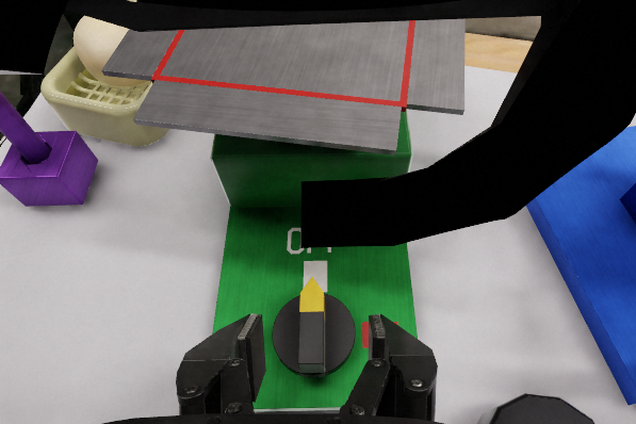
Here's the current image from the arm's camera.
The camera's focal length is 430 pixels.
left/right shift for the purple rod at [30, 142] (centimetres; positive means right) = -17.9
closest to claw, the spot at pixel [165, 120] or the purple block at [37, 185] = spot at pixel [165, 120]
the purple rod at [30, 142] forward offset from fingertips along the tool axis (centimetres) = 9.4
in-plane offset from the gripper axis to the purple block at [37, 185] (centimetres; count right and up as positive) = (-18.0, 5.6)
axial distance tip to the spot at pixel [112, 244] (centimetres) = 9.6
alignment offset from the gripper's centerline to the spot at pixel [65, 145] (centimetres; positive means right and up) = (-16.7, 8.1)
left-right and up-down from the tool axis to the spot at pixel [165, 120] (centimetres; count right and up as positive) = (-6.1, 9.3)
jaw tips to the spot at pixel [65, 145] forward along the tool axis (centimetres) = 10.9
